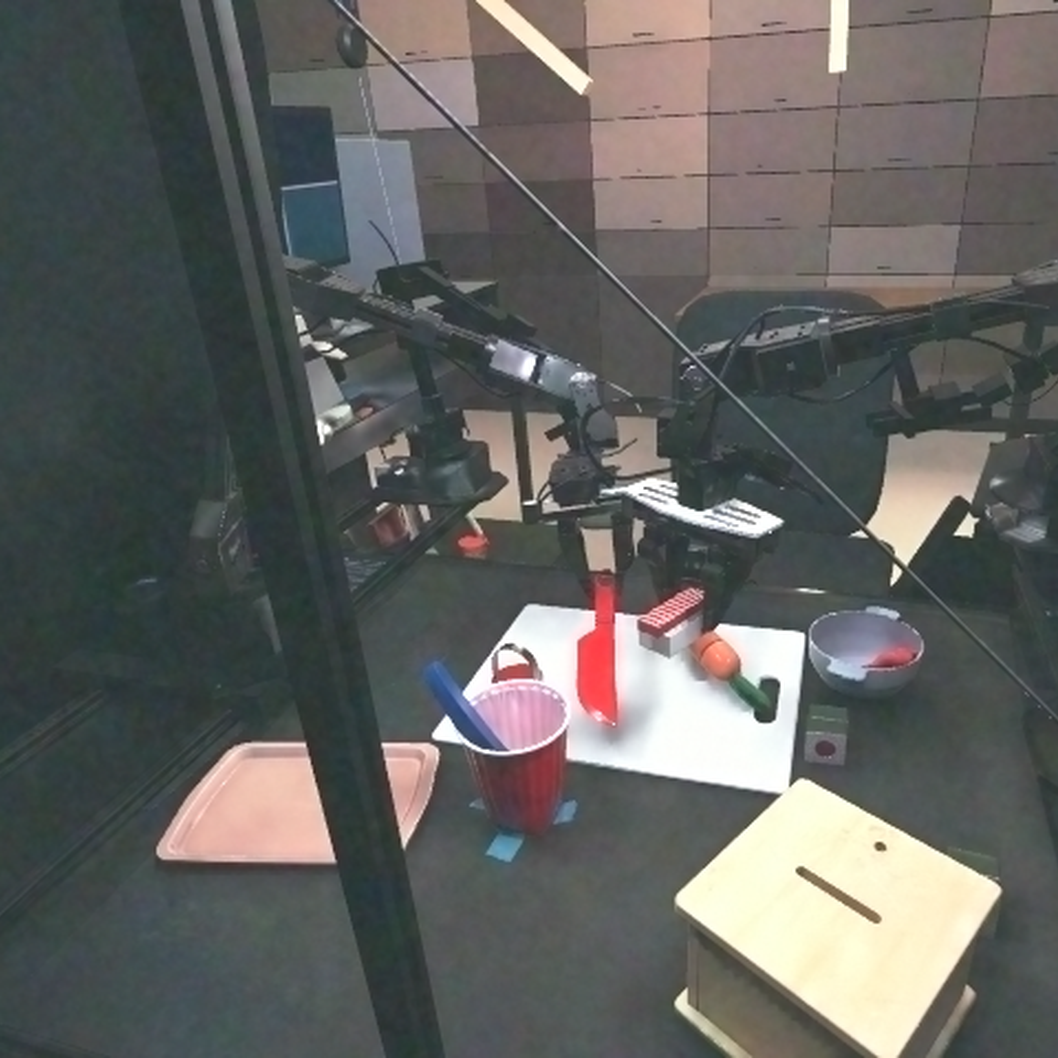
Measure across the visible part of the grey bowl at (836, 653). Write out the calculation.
True span ≈ 12.5 cm
Edges: (808, 653), (922, 653)
Span in the image = 922 - 808 = 114 px
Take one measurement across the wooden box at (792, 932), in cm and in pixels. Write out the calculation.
True span ≈ 20.6 cm
Edges: (694, 878), (961, 1024)
Span in the image = sqrt((961 - 694)^2 + (1024 - 878)^2) = 304 px
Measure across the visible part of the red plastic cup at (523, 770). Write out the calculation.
True span ≈ 13.5 cm
Edges: (505, 681), (536, 835)
Span in the image = sqrt((536 - 505)^2 + (835 - 681)^2) = 157 px
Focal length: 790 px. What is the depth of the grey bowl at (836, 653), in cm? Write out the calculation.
Depth = focal length * true span / span in the image = 790 * 12.5 / 114 = 86.6 cm
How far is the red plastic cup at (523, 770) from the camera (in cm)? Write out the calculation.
Depth = focal length * true span / span in the image = 790 * 13.5 / 157 = 67.9 cm
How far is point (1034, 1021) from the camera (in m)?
0.529
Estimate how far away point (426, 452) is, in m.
1.300
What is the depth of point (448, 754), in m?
0.791
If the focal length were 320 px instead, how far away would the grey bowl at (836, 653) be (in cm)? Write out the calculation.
Depth = focal length * true span / span in the image = 320 * 12.5 / 114 = 35.1 cm
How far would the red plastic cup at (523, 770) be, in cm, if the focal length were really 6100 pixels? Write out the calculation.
Depth = focal length * true span / span in the image = 6100 * 13.5 / 157 = 524.5 cm
